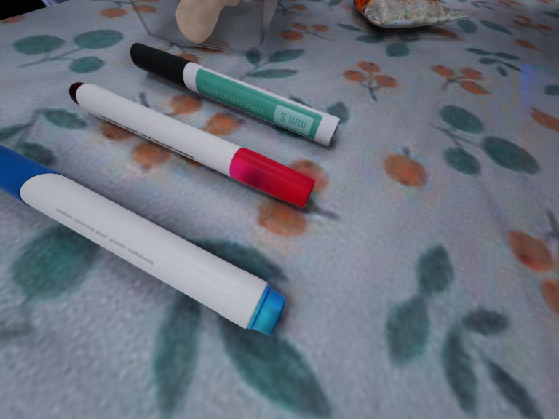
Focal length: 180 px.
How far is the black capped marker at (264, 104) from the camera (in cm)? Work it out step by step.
Physical size ~ 10.1 cm
Edges: (183, 72), (335, 132)
Apparent size = sqrt((335 - 183)**2 + (132 - 72)**2) = 163 px
Distance from the camera = focal length * physical size / apparent size = 180 * 10.1 / 163 = 11.2 cm
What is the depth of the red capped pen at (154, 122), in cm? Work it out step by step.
Physical size ~ 1.5 cm
Edges: (147, 138), (159, 112)
Apparent size = sqrt((159 - 147)**2 + (138 - 112)**2) = 29 px
Distance from the camera = focal length * physical size / apparent size = 180 * 1.5 / 29 = 9.3 cm
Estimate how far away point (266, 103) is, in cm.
10.7
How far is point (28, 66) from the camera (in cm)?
12.8
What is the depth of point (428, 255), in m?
0.087
